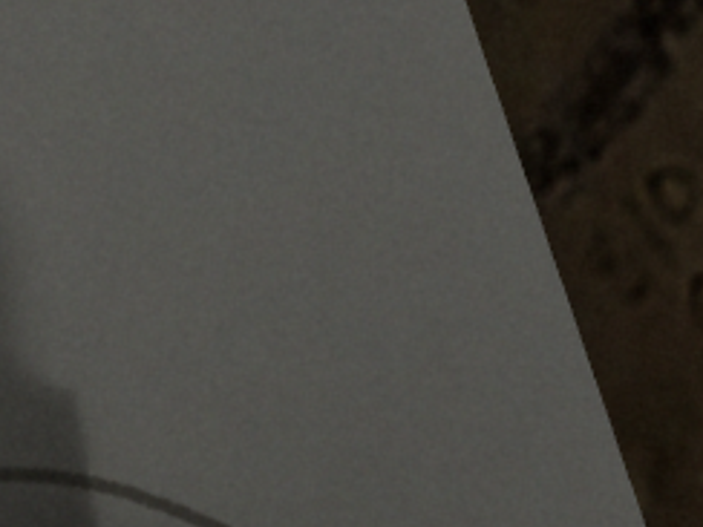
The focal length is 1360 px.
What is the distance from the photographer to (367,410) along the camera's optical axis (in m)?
0.138

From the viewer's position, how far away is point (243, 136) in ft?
0.440

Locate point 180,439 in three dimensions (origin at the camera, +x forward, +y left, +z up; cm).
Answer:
(13.6, 1.7, -1.8)

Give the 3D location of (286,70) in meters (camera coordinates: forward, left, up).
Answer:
(0.134, 0.006, 0.019)

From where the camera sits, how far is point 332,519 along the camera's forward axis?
139mm

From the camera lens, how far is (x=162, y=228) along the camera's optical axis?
134 millimetres

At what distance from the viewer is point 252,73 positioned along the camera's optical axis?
0.134m

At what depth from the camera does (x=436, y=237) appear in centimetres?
13.8

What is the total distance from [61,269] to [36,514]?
2.5 centimetres

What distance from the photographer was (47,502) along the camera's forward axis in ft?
0.440

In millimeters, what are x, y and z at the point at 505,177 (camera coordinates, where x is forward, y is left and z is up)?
(139, -15, 9)

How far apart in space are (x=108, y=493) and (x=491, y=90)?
55 millimetres

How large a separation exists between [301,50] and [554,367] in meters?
0.041

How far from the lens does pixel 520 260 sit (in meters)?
0.140

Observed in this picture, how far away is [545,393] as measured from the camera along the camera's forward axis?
14.1 cm
